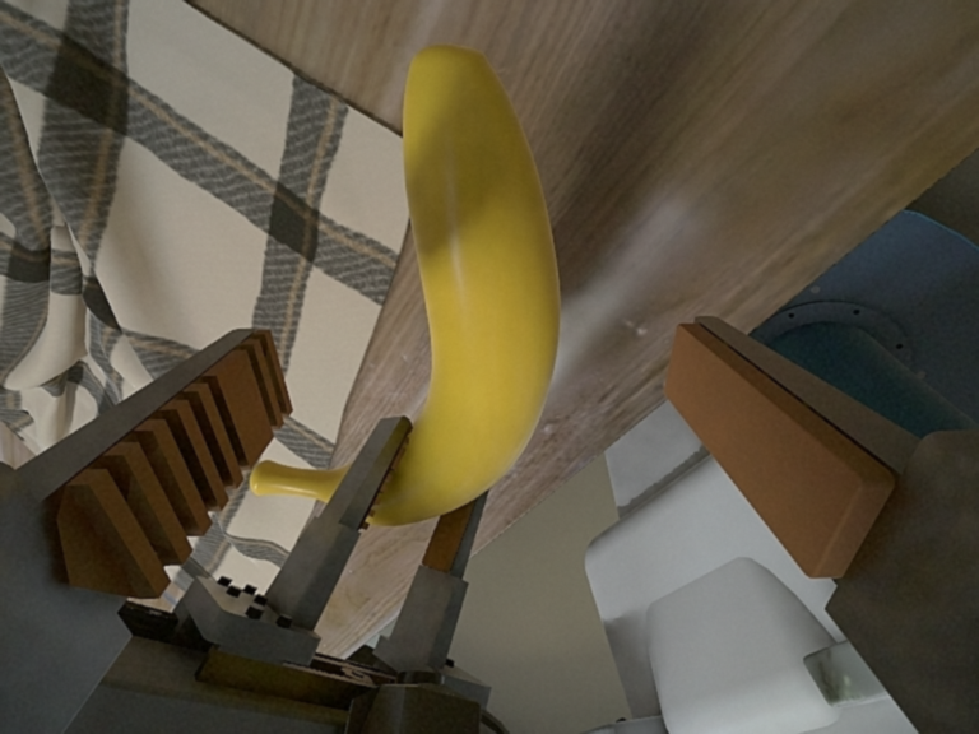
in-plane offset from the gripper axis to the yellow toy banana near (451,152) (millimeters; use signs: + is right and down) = (-4, -33)
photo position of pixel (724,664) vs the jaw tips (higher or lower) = lower
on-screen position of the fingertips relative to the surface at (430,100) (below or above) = below
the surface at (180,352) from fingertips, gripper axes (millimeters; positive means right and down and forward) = (-245, +112, +248)
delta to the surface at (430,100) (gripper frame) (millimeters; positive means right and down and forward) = (-8, -41, +19)
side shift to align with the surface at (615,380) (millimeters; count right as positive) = +78
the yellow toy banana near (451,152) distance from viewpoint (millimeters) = 74
